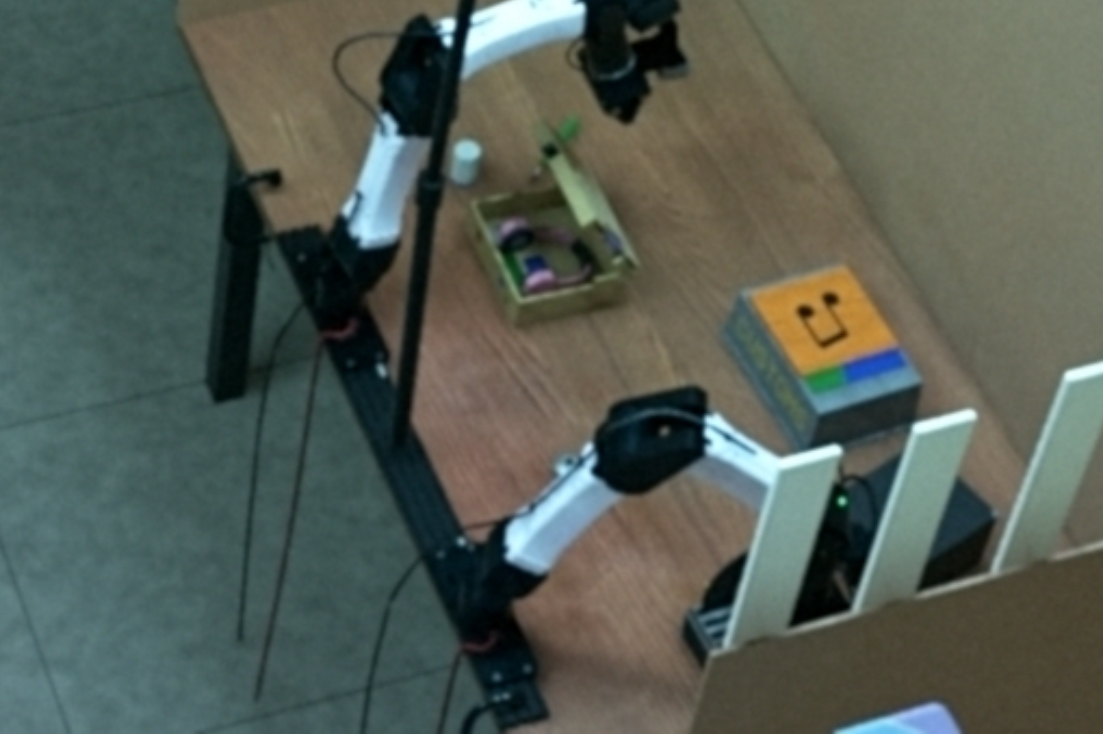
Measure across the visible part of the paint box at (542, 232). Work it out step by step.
True size ≈ 18.1 cm
Endpoints: (483, 264), (604, 200)
Size in pixels = sqrt((604 - 483)^2 + (264 - 200)^2) = 137 px
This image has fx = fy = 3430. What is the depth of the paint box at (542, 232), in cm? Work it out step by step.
Depth = focal length * true size / size in pixels = 3430 * 18.1 / 137 = 453.2 cm
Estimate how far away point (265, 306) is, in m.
5.39
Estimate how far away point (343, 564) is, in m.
5.06
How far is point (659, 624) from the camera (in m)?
4.15
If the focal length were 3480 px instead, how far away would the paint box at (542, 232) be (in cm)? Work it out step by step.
Depth = focal length * true size / size in pixels = 3480 * 18.1 / 137 = 459.8 cm
